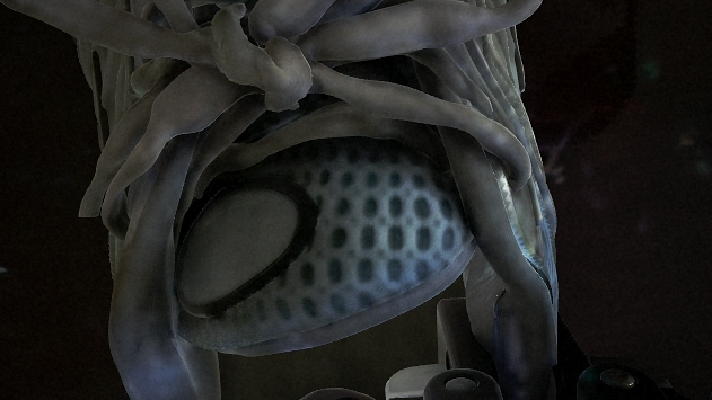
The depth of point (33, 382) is 250 millimetres.
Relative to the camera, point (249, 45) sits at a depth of 95 millimetres.
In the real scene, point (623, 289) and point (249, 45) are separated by 180 millimetres, point to point.
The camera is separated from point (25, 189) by 234 millimetres.
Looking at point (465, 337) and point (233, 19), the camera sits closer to point (233, 19).
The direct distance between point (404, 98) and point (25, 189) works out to 172 millimetres.
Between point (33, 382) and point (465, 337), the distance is 166 millimetres.
